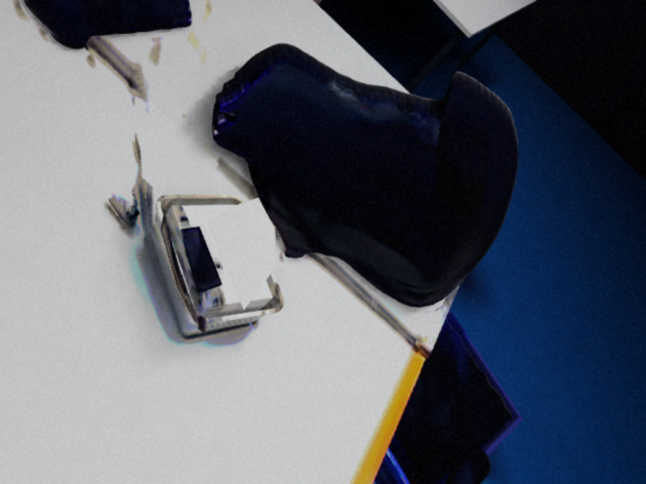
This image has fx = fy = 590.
What distance separates the point at (x=463, y=80) from the camera, in meters? The camera is 2.13 m from the point at (x=463, y=80).
Depth check: which is nearer the camera, the dark rectangular block at (x=202, y=270) or the point at (x=378, y=303)? The dark rectangular block at (x=202, y=270) is closest.
Find the depth of the point at (x=401, y=110). I need it in meters. About 2.00 m.
What is the distance between the camera and the point at (x=462, y=117), in meters? It's 2.04 m away.
Depth estimate for the point at (x=62, y=330), please. I need it in meters. The depth is 1.29 m.
Based on this photo, what's the distance between the point at (x=116, y=367) and the dark rectangular block at (x=202, y=270), in meters? Straight line: 0.29 m.
Estimate how far from the lens the point at (x=116, y=367) is. I need it in meters. 1.31 m from the camera.
